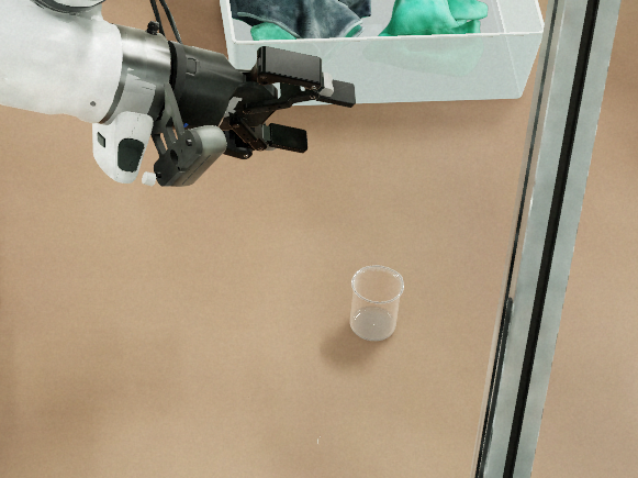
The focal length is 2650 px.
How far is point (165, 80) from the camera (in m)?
2.273
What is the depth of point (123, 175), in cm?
230.1
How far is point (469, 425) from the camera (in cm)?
246.4
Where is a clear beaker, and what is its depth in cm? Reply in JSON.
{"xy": [378, 313], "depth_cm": 249.6}
